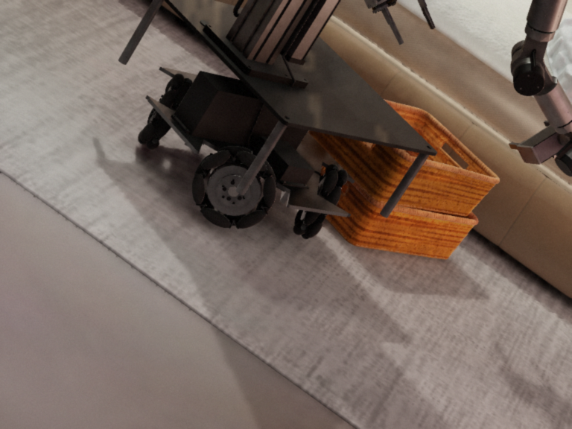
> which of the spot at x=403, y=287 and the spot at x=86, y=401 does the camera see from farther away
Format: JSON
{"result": "spot at x=403, y=287"}
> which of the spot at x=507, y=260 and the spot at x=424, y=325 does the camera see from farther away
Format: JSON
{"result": "spot at x=507, y=260"}
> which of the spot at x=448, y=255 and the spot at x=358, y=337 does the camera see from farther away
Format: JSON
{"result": "spot at x=448, y=255"}
